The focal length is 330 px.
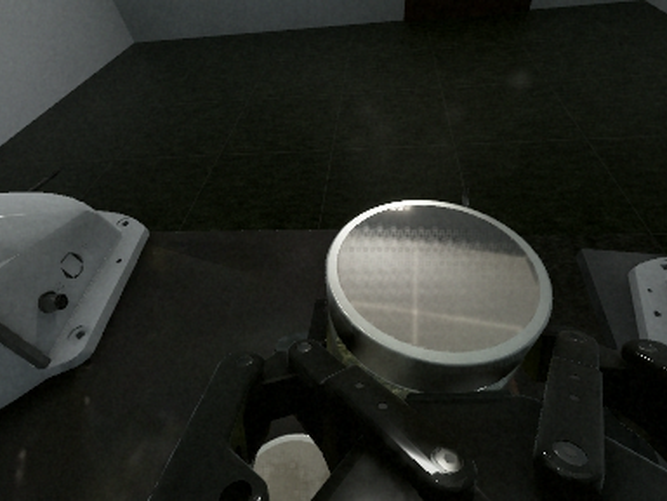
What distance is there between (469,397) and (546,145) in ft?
5.823

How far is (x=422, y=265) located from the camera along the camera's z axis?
0.116 m

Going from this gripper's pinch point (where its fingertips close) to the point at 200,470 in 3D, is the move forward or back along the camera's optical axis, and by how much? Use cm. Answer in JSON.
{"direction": "back", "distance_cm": 9.5}

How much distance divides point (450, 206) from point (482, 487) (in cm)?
10.3

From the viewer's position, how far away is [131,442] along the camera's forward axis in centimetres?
24.4

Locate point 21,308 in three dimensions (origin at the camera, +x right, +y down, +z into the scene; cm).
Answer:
(-23.0, 4.3, 26.1)

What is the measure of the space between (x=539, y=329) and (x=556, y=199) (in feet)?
4.770

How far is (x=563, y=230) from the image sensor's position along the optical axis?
1.164 metres

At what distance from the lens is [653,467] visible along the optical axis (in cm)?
6.6

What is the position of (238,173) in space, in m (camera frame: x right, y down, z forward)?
(-0.452, -0.379, 1.653)

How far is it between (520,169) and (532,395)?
38.24 inches

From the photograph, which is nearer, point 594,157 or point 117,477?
point 117,477

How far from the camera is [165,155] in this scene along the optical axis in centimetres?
184.0

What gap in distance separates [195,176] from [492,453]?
5.919ft

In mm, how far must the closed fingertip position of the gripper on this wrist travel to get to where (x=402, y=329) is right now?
70

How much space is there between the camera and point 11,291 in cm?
25.5

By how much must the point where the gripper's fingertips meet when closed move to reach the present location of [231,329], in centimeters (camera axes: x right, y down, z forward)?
(-12.6, 4.1, 12.7)

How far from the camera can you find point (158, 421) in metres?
0.251

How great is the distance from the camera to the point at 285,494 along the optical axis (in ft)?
0.647

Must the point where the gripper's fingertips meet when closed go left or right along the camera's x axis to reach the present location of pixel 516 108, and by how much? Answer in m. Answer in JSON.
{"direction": "right", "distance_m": 0.945}

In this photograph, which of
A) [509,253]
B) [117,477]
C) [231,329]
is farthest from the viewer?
[231,329]

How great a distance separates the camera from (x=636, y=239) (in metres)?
1.097

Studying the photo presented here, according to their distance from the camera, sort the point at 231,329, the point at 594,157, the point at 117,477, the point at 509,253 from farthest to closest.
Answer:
1. the point at 594,157
2. the point at 231,329
3. the point at 117,477
4. the point at 509,253

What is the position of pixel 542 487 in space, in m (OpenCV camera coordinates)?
(0.042, 0.047, 0.064)

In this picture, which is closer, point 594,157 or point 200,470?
point 200,470

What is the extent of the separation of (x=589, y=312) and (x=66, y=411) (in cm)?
120.4

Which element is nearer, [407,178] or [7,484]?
[7,484]
